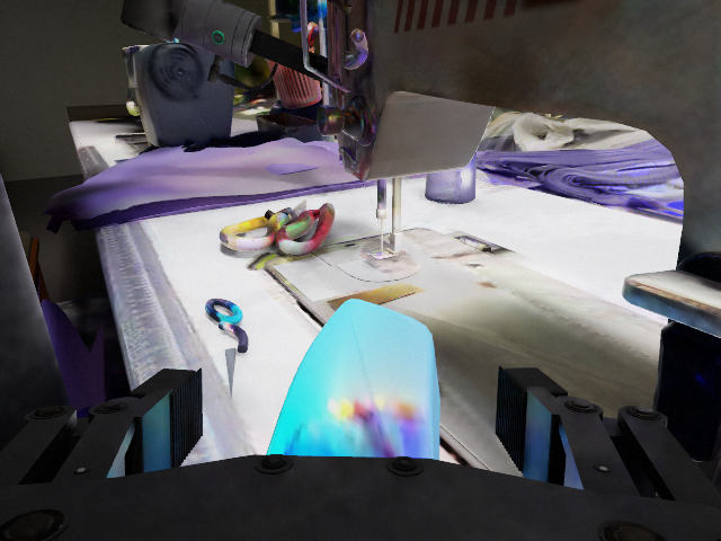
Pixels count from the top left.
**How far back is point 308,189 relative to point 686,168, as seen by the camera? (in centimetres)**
Roughly 48.7 cm.

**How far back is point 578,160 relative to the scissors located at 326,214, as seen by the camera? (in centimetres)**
Roughly 23.0 cm.

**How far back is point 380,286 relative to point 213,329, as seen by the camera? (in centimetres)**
Roughly 5.5 cm.

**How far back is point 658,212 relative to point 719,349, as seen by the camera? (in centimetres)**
Roughly 40.8 cm.

